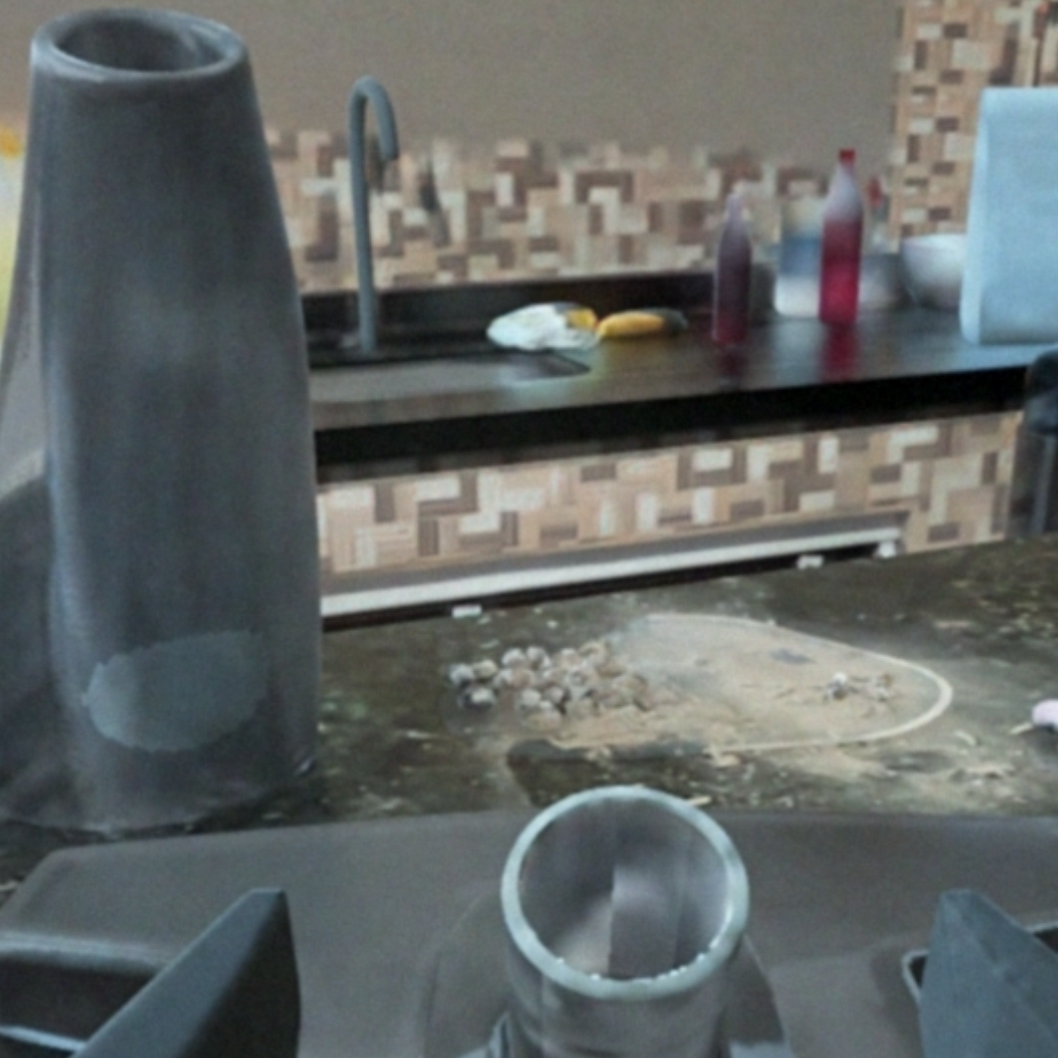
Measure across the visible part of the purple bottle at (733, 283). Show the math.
Actual size ≈ 17.4 cm
Opposite edges: (733, 195), (733, 340)
Apparent size = 340 − 195 = 145 px
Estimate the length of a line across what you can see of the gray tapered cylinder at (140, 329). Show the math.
Actual size ≈ 18.8 cm
Opposite edges: (140, 8), (140, 826)
Apparent size = 826 − 8 = 818 px
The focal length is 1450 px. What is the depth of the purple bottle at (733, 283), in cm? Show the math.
Distance from the camera = focal length × actual size / apparent size = 1450 × 17.4 / 145 = 174.0 cm
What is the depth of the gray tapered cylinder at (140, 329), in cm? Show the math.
Distance from the camera = focal length × actual size / apparent size = 1450 × 18.8 / 818 = 33.3 cm
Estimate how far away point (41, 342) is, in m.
0.317
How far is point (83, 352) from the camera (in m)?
0.314
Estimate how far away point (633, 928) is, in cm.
19.8
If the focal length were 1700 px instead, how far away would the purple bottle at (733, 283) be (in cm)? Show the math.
Distance from the camera = focal length × actual size / apparent size = 1700 × 17.4 / 145 = 204.0 cm
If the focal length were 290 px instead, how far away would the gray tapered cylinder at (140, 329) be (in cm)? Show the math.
Distance from the camera = focal length × actual size / apparent size = 290 × 18.8 / 818 = 6.7 cm
